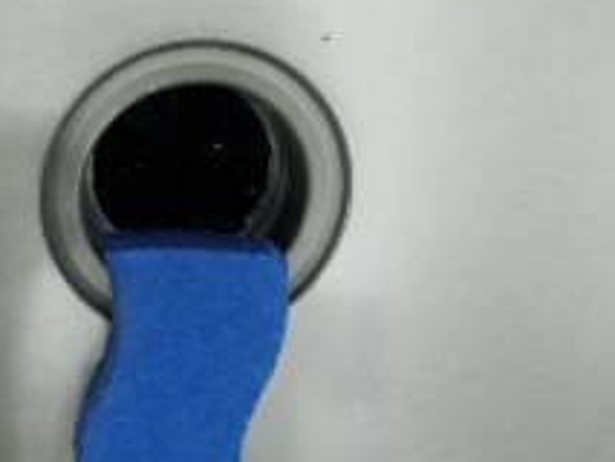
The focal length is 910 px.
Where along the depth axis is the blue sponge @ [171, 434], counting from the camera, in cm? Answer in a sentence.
In camera coordinates, the blue sponge @ [171, 434] has a depth of 34.6 cm.
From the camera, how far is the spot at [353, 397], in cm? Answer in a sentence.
The spot at [353, 397] sits 39.1 cm from the camera.
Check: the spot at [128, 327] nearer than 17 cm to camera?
nope
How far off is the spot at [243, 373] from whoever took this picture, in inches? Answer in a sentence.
In camera coordinates, the spot at [243, 373] has a depth of 13.7 in.
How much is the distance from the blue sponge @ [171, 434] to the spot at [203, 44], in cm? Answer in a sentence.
The blue sponge @ [171, 434] and the spot at [203, 44] are 14.7 cm apart.
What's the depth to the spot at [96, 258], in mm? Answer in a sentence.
In this image, the depth of the spot at [96, 258] is roughly 351 mm.
